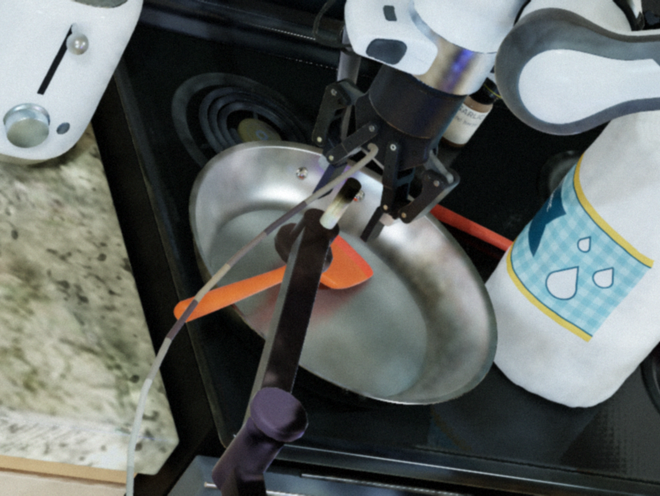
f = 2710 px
Prompt: From the camera's viewpoint, is the coil near 240,97 closer in than the spot at 293,327? Return a boolean.
Response: false

Prompt: depth of the spot at 506,151
Tell me briefly.
Response: Around 281 cm.

Prompt: I'm checking: the spot at 596,198 further than 100 cm from the camera? Return a boolean.
Response: true

Prompt: The spot at 506,151 and the coil near 240,97: distance? Tell me briefly.
Response: About 33 cm, straight-line.

Prompt: What's the distance to the spot at 176,39 from the camera position? Answer in a sentence.
Response: It's 265 cm away.

Prompt: How far does the spot at 295,199 lie from the point of view of this shot? Tell me briefly.
Response: Maybe 254 cm.

